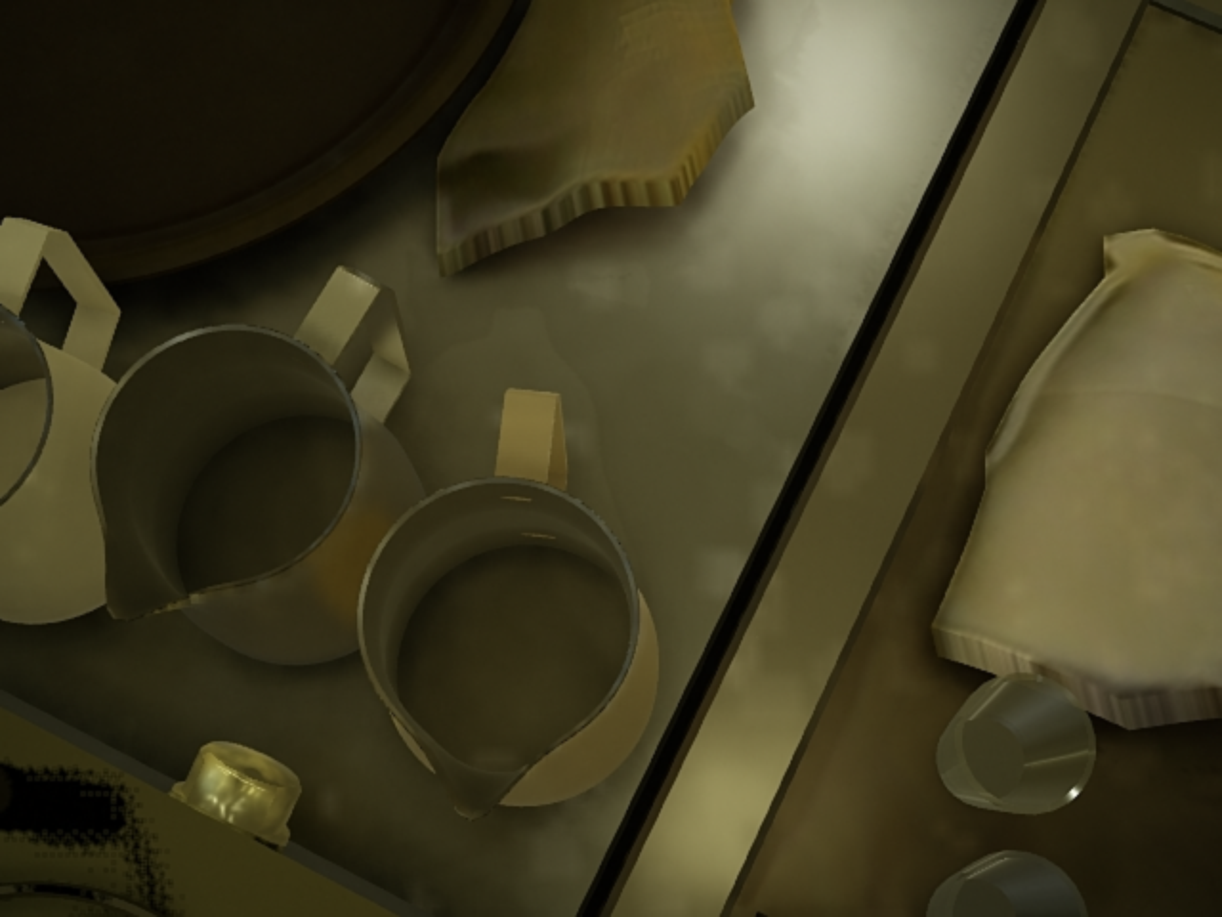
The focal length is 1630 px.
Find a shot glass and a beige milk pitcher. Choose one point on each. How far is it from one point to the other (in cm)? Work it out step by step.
Shot glass: at (1007, 749), depth ~ 52.0 cm
Beige milk pitcher: at (480, 681), depth ~ 52.2 cm
Difference in the image plane ~ 16.9 cm
Depth difference = 52.2 - 52.0 = 0.2 cm
Straight-line distance = sqrt(difference in the image plane**2 + depth difference**2) = sqrt(16.9**2 + 0.2**2) = 16.9 cm
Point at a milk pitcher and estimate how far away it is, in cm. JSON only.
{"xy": [251, 482], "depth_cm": 54.0}
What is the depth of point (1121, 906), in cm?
50.7
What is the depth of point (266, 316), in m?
0.56
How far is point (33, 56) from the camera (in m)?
0.58
